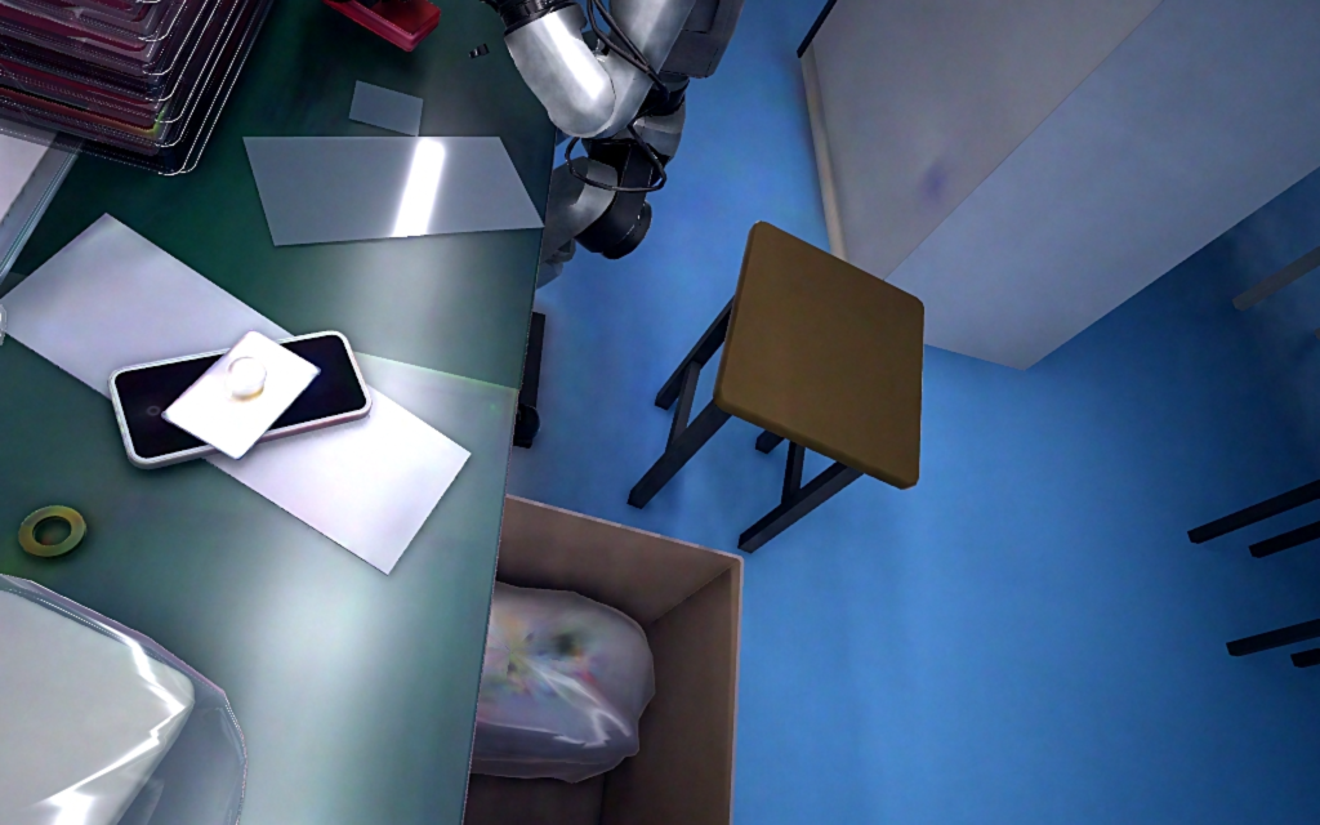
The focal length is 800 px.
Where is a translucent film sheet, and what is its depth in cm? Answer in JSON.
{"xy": [290, 169], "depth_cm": 68.8}
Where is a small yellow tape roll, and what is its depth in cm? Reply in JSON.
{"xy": [41, 516], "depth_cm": 49.1}
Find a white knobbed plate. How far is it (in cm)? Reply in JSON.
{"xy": [268, 370], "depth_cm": 58.1}
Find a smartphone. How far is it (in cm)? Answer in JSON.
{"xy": [142, 433], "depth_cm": 53.0}
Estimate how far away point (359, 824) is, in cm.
48.5
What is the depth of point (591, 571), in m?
1.122
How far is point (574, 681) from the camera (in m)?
1.019
